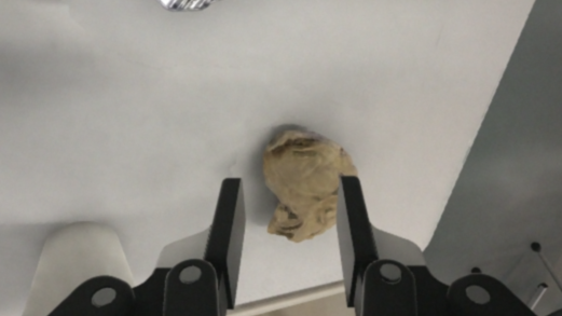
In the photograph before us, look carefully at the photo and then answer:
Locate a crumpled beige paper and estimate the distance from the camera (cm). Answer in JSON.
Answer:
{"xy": [314, 188], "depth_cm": 27.4}

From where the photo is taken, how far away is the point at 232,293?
11.0cm

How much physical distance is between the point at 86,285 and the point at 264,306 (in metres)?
0.32

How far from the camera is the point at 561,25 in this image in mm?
1497

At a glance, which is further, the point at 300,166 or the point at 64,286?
the point at 300,166

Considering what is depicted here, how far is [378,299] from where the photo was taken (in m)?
0.09

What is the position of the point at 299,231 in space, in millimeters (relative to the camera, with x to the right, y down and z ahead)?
(14, 55, 291)

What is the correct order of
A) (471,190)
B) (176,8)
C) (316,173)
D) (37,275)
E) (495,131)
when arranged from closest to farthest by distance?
(176,8)
(37,275)
(316,173)
(495,131)
(471,190)

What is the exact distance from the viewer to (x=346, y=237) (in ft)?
0.37

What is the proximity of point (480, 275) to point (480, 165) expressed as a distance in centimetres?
185.4

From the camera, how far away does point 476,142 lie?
1644mm

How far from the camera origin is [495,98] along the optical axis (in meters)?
1.55

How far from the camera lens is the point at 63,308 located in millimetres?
86

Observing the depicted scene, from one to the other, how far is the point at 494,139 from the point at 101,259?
1788 mm

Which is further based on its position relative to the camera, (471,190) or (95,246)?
(471,190)

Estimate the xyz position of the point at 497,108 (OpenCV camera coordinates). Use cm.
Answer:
(88.3, -20.1, 158.9)

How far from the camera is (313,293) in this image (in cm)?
41.2

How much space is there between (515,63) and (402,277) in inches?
66.78
